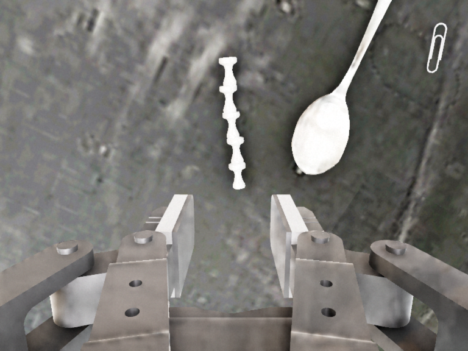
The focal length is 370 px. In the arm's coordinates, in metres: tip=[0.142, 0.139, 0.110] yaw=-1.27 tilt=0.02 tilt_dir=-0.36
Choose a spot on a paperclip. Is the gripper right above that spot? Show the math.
Paperclip: pixel (442, 44)
Spot straight below the gripper: (231, 168)
Error right in the image ≈ 0.123 m
Error up in the image ≈ 0.072 m
Image right, in the arm's axes = (cos(yaw), sin(yaw)) = (cos(-1.27), sin(-1.27)) = (0.296, -0.955)
Image up, in the arm's axes = (-sin(yaw), cos(yaw)) = (0.955, 0.296)
Move = error right × image right + error up × image up = 0.123 × (0.296, -0.955) + 0.072 × (0.955, 0.296) = (0.105, -0.096) m
Goal = tip + move = (0.142, 0.139) + (0.105, -0.096) = (0.247, 0.043) m
Distance to move = √(0.105² + (-0.096)²) = 0.142 m
Lined up (within 0.02 m)? 0.142 ≥ 0.02, so no
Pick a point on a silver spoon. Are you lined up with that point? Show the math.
Silver spoon: pixel (319, 119)
Spot straight below the gripper: (231, 168)
Error right in the image ≈ 0.054 m
Error up in the image ≈ 0.028 m
Image right, in the arm's axes = (cos(yaw), sin(yaw)) = (cos(-1.27), sin(-1.27)) = (0.296, -0.955)
Image up, in the arm's axes = (-sin(yaw), cos(yaw)) = (0.955, 0.296)
Move = error right × image right + error up × image up = 0.054 × (0.296, -0.955) + 0.028 × (0.955, 0.296) = (0.043, -0.043) m
Goal = tip + move = (0.142, 0.139) + (0.043, -0.043) = (0.185, 0.096) m
Distance to move = √(0.043² + (-0.043)²) = 0.061 m
Lined up (within 0.02 m)? 0.061 ≥ 0.02, so no
